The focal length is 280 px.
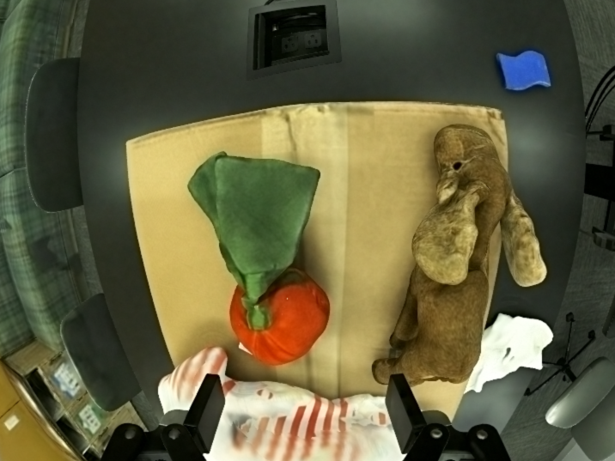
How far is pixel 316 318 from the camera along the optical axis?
19.1 centimetres

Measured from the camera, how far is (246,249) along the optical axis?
16.4 centimetres

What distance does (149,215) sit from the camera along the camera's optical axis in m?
0.247

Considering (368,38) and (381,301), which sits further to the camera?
(368,38)

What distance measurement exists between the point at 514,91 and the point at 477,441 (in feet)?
1.811

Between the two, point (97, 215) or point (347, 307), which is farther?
point (97, 215)

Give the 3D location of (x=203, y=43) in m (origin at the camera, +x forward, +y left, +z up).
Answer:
(0.444, 0.207, 0.374)

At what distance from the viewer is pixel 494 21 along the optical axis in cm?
33.9

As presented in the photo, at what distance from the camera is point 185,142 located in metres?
0.222

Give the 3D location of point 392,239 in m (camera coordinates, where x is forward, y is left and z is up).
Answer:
(0.218, -0.069, -0.007)

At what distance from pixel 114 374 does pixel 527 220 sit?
4.506 feet

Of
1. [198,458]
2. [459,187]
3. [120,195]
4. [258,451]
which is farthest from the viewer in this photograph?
[120,195]

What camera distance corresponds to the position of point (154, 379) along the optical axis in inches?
28.26

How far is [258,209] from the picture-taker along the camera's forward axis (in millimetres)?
166

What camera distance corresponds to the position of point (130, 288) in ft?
2.060

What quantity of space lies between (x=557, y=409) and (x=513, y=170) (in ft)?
4.708

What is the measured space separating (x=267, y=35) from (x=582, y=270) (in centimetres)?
185.1
